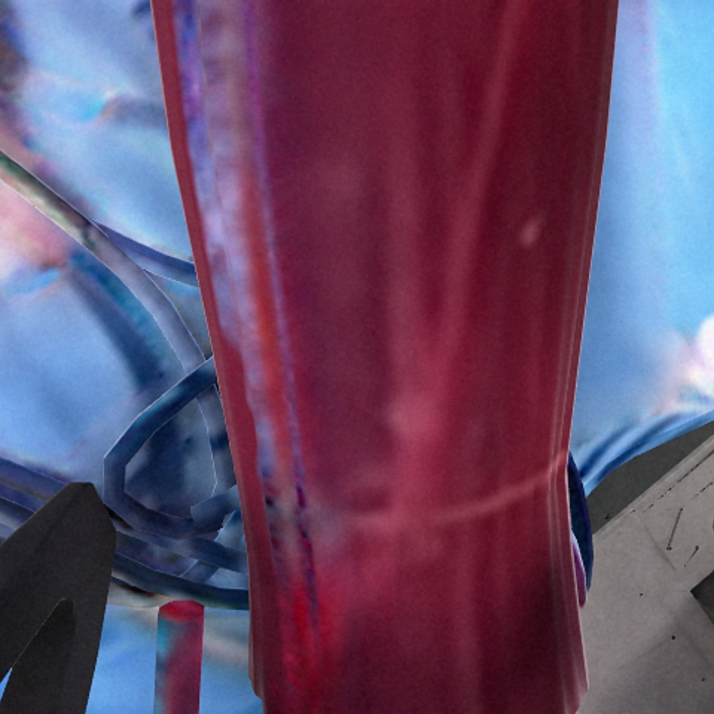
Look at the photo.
Q: How far away along the pointing direction is pixel (240,351) from the gripper fingertips?
A: 1 centimetre.
Q: Hey, is the hand aimed at pixel (432,36) to within about 2 centimetres? Answer yes or no.
A: No.
Q: What is the remaining forward travel for the fingers to reach pixel (591,201)?
A: 3 centimetres.
Q: How far past the fingertips, in the pointing direction, is pixel (432,36)?
A: 3 centimetres.
Q: To grab pixel (240,351), do I steer left or right?
A: Left.
